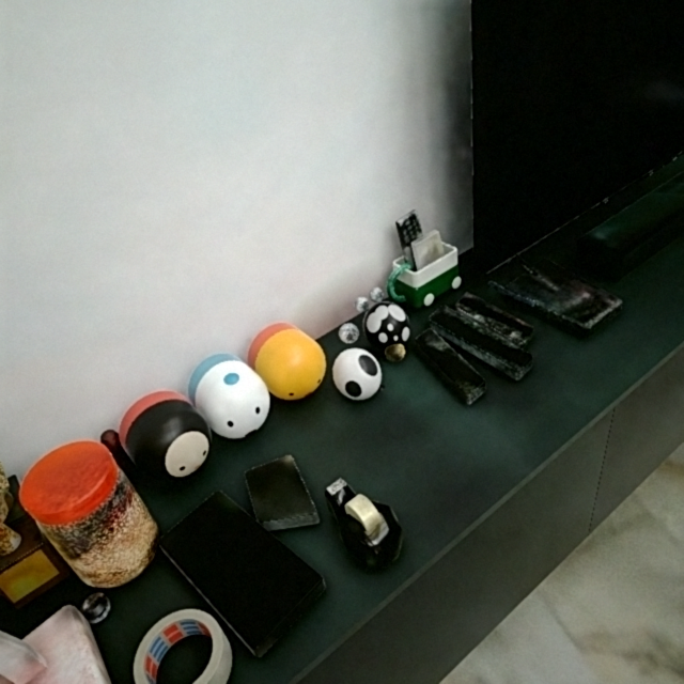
which nearer the clear jar near (123,532) vs the small black remote near (447,368) ... the clear jar
closer: the spot at (627,138) or the black box near (227,577) ... the black box near (227,577)
more distant: the spot at (550,215) or the spot at (457,430) ... the spot at (550,215)
depth reading for the spot at (440,198) ... 1073 millimetres
the spot at (654,448)/the spot at (408,638) farther from lens ... the spot at (654,448)
